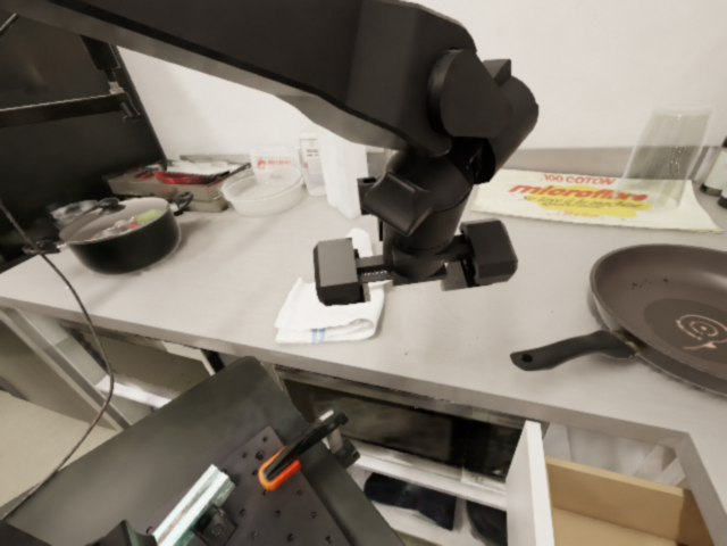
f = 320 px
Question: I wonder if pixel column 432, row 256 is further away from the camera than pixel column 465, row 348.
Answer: no

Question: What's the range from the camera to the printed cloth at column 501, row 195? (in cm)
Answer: In camera coordinates, the printed cloth at column 501, row 195 has a depth of 93.1 cm.

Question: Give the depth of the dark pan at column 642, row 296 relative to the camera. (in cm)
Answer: The dark pan at column 642, row 296 lies at roughly 56.1 cm from the camera.

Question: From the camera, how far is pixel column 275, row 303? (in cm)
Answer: The camera sees pixel column 275, row 303 at a depth of 66.0 cm.

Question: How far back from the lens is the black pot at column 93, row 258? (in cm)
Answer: Measured from the camera, the black pot at column 93, row 258 is 75.9 cm away.

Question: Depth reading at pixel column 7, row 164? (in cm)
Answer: Measured from the camera, pixel column 7, row 164 is 93.3 cm away.

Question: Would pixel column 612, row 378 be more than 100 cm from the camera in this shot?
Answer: no

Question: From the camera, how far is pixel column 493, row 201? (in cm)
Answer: The photo places pixel column 493, row 201 at a depth of 90.7 cm.

